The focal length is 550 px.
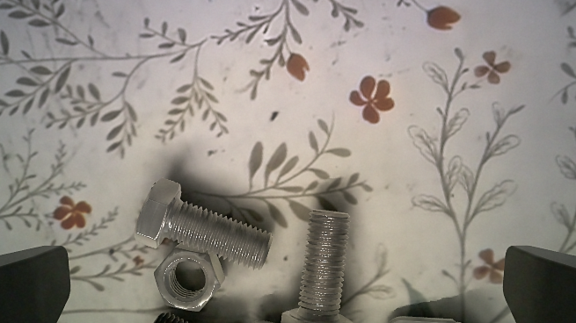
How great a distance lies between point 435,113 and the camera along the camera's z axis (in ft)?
0.682

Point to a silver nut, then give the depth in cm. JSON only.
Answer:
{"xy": [213, 276], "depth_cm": 20.5}

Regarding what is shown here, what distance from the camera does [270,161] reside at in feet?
0.702

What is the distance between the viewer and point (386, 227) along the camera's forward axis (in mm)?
212

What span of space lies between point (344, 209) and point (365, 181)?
14 millimetres

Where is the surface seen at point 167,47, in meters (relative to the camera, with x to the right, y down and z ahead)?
(-0.047, -0.045, 0.214)

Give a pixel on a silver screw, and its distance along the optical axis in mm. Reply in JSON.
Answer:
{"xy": [323, 271], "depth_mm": 196}

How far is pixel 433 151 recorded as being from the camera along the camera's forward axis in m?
0.209

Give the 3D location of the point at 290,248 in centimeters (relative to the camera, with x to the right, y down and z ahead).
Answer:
(0.1, 3.5, 21.5)

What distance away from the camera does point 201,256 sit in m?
0.205

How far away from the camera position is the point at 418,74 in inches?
8.17

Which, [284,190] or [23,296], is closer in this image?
[23,296]

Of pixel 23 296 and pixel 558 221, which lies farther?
pixel 558 221

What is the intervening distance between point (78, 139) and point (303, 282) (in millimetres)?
106

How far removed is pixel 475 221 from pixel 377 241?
38 millimetres

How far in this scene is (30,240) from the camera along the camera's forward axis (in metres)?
0.223

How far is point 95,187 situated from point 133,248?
0.095 ft

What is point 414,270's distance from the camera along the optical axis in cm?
21.2
